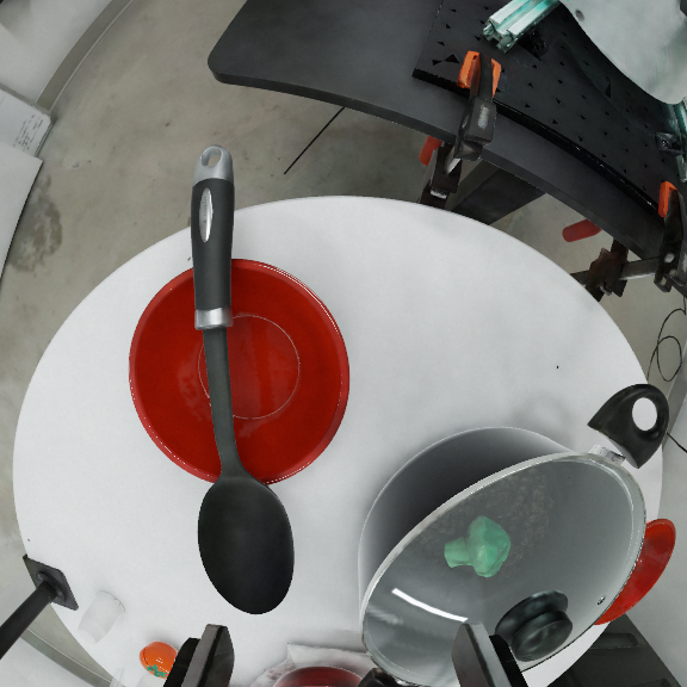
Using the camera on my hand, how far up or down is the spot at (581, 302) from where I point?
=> Moving 128 mm up aligns it.
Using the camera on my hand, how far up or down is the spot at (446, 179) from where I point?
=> Moving 216 mm up aligns it.
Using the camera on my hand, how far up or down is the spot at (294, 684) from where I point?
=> Moving 292 mm down aligns it.
